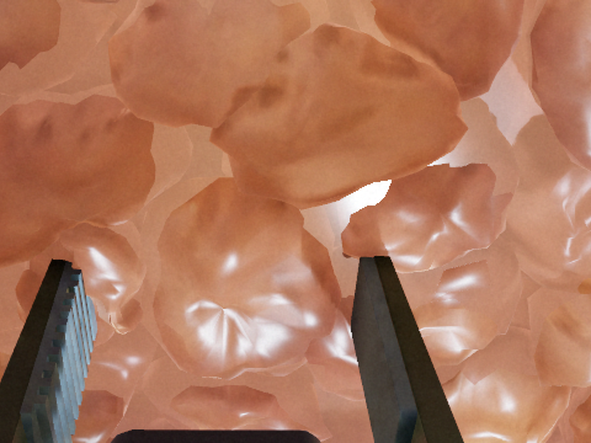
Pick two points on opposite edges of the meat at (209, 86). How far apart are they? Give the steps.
True size: about 2.2 cm
Edges: (209, 13), (209, 127)
Apparent size = 127 - 13 = 114 px
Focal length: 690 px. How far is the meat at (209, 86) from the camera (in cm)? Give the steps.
Distance = focal length * true size / apparent size = 690 * 2.2 / 114 = 13.3 cm
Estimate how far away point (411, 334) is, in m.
0.136
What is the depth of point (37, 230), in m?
0.144
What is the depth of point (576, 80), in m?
0.134
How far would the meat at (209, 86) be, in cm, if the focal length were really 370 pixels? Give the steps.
Distance = focal length * true size / apparent size = 370 * 2.2 / 114 = 7.1 cm
